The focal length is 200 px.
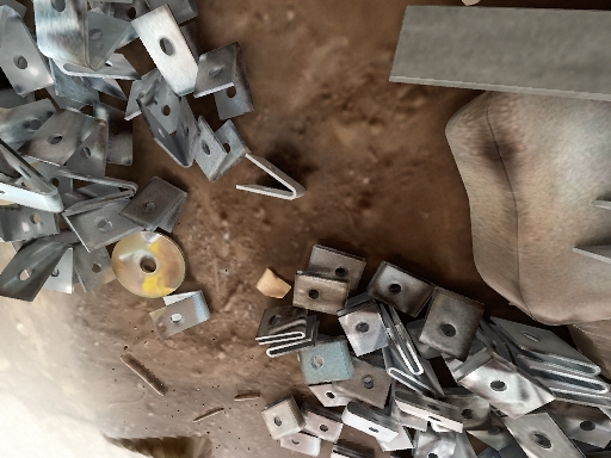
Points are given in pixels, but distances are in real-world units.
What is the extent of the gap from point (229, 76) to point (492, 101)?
0.461 ft

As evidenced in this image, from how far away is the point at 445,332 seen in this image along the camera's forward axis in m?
0.152

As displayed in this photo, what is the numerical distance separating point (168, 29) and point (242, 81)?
0.162 ft

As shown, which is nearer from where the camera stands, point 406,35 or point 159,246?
point 406,35

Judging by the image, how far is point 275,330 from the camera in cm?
16.1

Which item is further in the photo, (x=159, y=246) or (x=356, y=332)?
(x=159, y=246)

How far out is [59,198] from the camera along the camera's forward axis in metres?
0.135

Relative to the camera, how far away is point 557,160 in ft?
0.286

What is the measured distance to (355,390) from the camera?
16.1 cm

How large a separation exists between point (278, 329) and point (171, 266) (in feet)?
0.388

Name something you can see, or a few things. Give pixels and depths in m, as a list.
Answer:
- yellow brown disc (129,272): 0.190 m
- open bracket (74,41): 0.108 m
- grey flat steel bar (487,36): 0.074 m
- closed bracket (331,289): 0.153 m

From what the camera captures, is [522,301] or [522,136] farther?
[522,301]

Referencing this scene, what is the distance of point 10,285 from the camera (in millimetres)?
139

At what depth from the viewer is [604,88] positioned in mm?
71

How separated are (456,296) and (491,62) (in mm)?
135

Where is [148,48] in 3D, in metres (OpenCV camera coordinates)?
(-0.105, -0.121, 0.134)

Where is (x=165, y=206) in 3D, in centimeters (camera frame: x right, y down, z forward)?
(-11.6, -1.8, 16.5)

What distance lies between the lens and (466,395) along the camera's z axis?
0.504ft
